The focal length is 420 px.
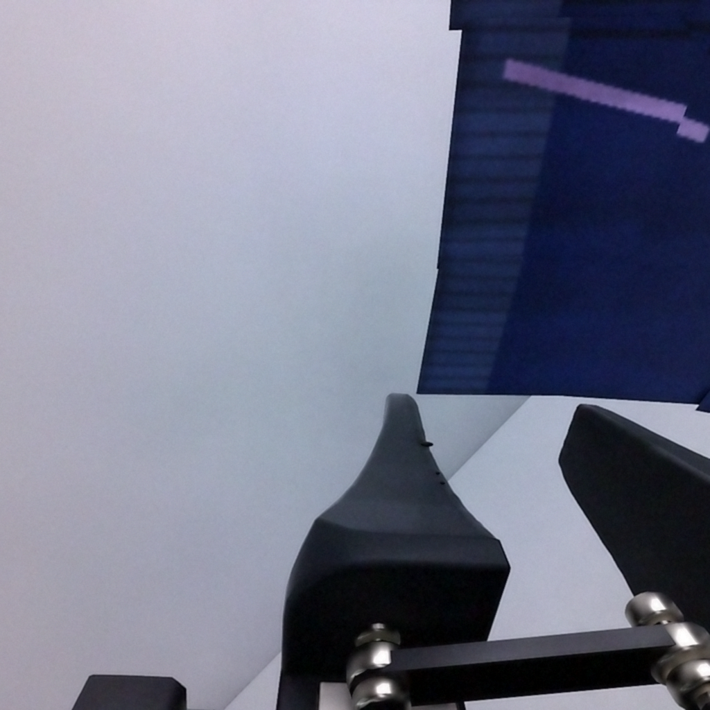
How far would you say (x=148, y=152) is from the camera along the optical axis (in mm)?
399

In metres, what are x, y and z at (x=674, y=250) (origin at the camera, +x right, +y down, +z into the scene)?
(0.126, -0.041, 0.164)

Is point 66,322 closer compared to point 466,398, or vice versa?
point 66,322

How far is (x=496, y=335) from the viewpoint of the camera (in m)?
0.180

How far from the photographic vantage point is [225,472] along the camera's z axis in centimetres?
55.0

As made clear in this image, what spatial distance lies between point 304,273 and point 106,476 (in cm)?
35.5

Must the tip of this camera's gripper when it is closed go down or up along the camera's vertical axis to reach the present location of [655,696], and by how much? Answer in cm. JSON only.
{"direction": "down", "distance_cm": 24.8}

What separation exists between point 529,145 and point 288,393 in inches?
16.81

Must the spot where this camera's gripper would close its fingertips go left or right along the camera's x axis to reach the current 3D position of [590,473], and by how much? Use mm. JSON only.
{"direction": "right", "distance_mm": 23}

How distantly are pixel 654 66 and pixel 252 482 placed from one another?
0.559m

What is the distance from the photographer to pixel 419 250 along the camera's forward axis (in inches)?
19.24

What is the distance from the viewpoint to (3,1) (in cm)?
34.0

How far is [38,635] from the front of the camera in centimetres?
58.9

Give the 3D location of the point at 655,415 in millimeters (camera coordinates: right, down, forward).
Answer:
(323, 65, 446)

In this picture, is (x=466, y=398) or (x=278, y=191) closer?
(x=278, y=191)

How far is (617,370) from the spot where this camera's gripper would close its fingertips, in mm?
113

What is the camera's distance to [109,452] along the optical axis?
0.506 m

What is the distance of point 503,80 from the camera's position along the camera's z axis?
13.1 cm

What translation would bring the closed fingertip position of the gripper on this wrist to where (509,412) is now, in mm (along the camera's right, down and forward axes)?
(189, 64, 488)

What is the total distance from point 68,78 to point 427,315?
42.5 centimetres

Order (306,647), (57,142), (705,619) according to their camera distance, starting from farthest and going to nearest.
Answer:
(57,142)
(705,619)
(306,647)

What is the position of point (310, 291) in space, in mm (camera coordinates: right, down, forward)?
(-52, -74, 481)

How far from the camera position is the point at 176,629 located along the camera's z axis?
2.093 ft

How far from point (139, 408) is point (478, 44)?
49.6 cm

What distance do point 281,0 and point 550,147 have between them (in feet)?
1.204

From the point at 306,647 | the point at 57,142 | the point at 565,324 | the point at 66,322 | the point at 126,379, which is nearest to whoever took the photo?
the point at 306,647

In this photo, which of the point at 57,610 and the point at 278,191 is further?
the point at 57,610
